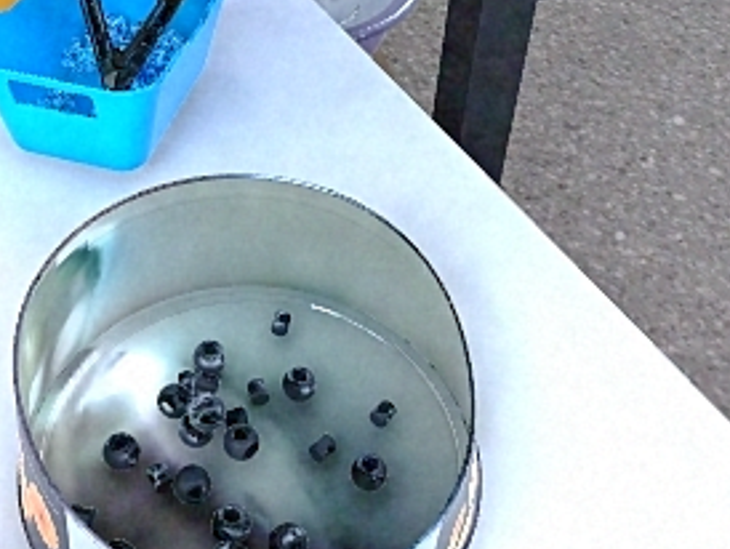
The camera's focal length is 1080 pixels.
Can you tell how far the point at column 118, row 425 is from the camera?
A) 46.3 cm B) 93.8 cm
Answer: A
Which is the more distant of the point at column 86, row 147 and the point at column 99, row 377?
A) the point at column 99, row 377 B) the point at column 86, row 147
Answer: B
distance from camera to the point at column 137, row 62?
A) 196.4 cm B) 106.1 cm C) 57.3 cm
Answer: C
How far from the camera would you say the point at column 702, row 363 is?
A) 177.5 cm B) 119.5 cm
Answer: B
